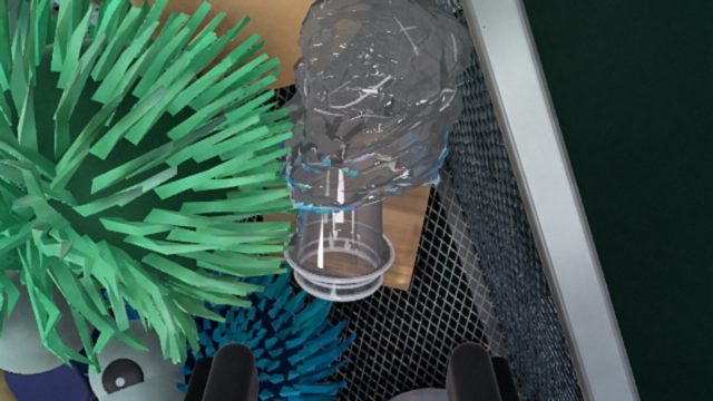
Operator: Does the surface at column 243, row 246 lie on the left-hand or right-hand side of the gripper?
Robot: left
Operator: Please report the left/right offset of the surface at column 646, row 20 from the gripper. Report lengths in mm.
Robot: right by 92 mm
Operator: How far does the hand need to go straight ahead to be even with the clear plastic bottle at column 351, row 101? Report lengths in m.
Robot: 0.021 m
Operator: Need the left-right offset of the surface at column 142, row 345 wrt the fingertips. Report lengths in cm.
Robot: left by 5.3 cm
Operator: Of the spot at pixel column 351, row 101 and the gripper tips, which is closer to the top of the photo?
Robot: the spot at pixel column 351, row 101
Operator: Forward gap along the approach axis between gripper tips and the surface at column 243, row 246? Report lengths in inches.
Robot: 0.7 in
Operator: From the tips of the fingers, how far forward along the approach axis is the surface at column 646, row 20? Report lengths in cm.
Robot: 8.7 cm
